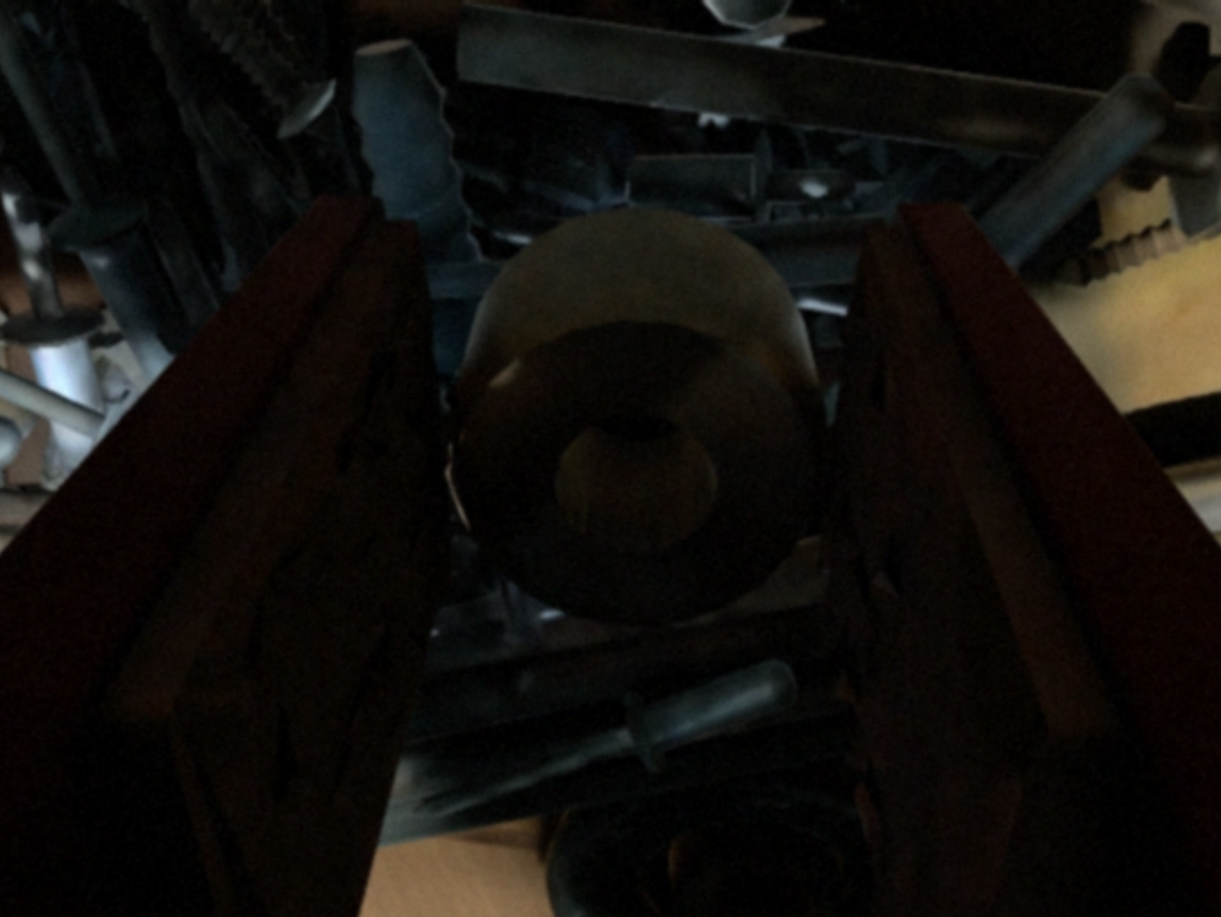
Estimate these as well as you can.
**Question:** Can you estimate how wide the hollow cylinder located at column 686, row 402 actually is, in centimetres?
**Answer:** About 2.1cm

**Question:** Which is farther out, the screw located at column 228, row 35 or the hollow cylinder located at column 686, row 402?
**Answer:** The screw

